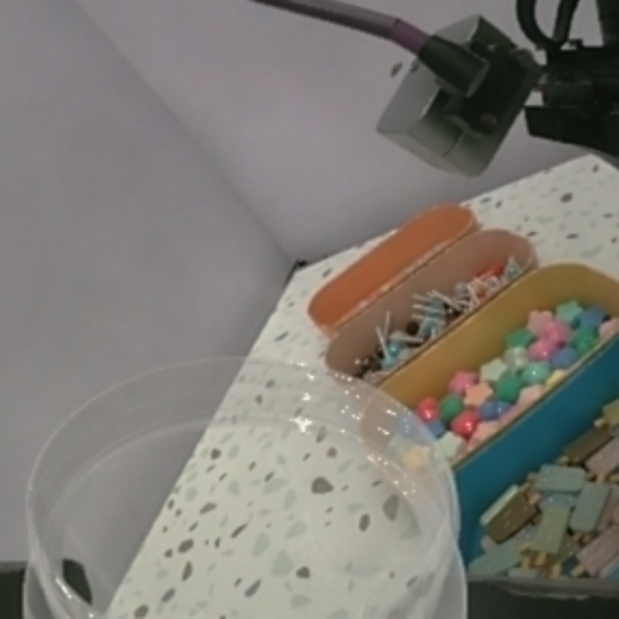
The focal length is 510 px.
1. How far do you reckon the clear jar at pixel (256, 491) is from point (514, 194)?
Around 20.7 inches
2. What's the camera's distance to the ice lolly at pixel (557, 525)?
Around 8.5 inches
3. the pink box at pixel (342, 347) or point (280, 342) nearer to camera
The pink box at pixel (342, 347)
4. Which object lies further away from the lens, the blue box at pixel (531, 448) or the orange box at pixel (325, 310)?
The orange box
5. Work out whether the yellow box at pixel (426, 375) or point (514, 194) is the more distant one.
Point (514, 194)
6. So which is further, point (589, 418) or the clear jar at pixel (256, 491)?
Point (589, 418)
7. Please determine whether point (308, 168) is closer to the camera than point (589, 441).
No
